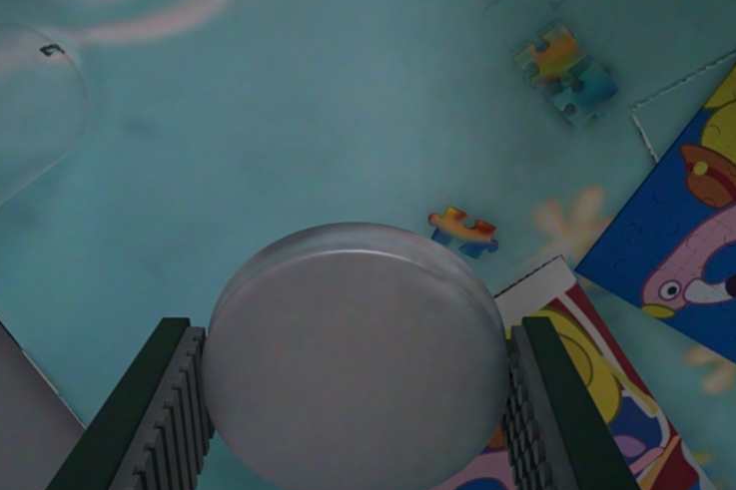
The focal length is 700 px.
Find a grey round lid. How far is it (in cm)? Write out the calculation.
Location: (317, 379)
Opposite edges: (200, 363), (508, 363)
Span in pixels = 508 - 200 = 308 px
Physical span ≈ 5.1 cm
Distance = focal length · physical span / span in pixels = 700 · 5.1 / 308 = 11.6 cm
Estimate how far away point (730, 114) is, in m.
0.22
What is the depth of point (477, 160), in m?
0.23
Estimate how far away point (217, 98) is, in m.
0.23
